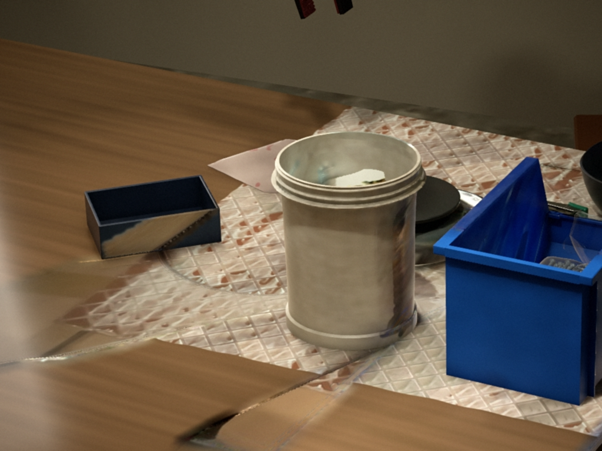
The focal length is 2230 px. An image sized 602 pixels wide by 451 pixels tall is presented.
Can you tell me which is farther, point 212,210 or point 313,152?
point 212,210

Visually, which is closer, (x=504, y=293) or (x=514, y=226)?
(x=504, y=293)

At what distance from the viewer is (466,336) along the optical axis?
6.823 ft

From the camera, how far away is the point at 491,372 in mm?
2083

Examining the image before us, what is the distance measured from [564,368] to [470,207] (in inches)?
14.75

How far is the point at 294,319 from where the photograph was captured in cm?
218.5

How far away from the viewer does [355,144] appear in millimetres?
2191

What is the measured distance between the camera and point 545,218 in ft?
7.422

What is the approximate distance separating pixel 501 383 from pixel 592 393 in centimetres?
8.5

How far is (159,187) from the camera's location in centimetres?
242.8

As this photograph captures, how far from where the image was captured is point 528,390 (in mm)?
2071

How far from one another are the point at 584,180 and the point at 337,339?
1.260ft

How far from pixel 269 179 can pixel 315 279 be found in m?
0.379

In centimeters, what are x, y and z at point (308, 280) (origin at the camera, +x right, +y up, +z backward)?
(0.8, -5.3, -214.2)

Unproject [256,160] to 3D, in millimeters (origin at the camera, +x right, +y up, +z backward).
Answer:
(-51, 75, -2546)

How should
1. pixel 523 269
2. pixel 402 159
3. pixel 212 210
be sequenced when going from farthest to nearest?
pixel 212 210 → pixel 402 159 → pixel 523 269

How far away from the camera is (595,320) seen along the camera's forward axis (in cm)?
202.7
